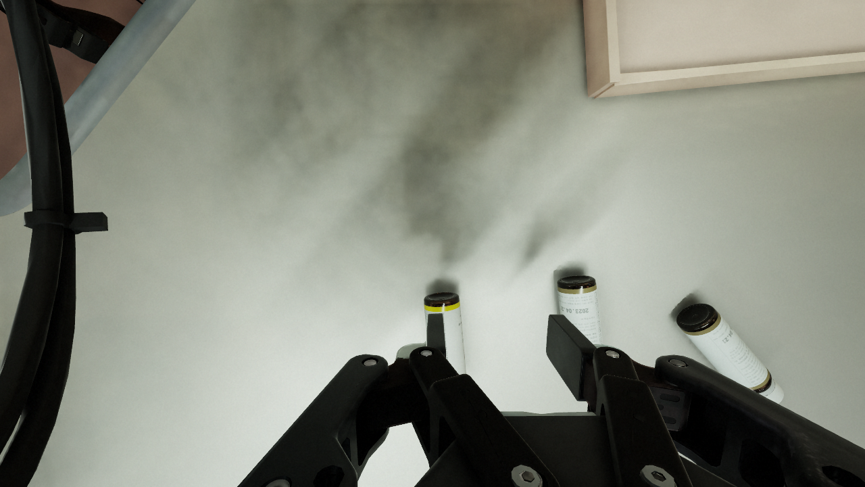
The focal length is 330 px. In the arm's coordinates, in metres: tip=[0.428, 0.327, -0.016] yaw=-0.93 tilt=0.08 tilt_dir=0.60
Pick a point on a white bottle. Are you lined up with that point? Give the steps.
White bottle: pixel (747, 364)
Spot straight below the gripper: (474, 295)
Offset right in the picture ≈ 0.175 m
Offset up in the picture ≈ -0.040 m
Picture right, in the arm's axes = (cos(yaw), sin(yaw)) = (cos(-0.93), sin(-0.93)) = (0.598, -0.802)
Picture up, in the arm's axes = (-sin(yaw), cos(yaw)) = (0.802, 0.598)
Move = offset right * picture right + offset up * picture up = 0.175 * (0.598, -0.802) + (-0.040) * (0.802, 0.598) = (0.073, -0.164) m
Target = tip + move = (0.428, 0.327) + (0.073, -0.164) = (0.501, 0.163) m
Distance to move = sqrt(0.073^2 + (-0.164)^2) = 0.180 m
Lined up (within 0.02 m)? 0.180 >= 0.02, so no
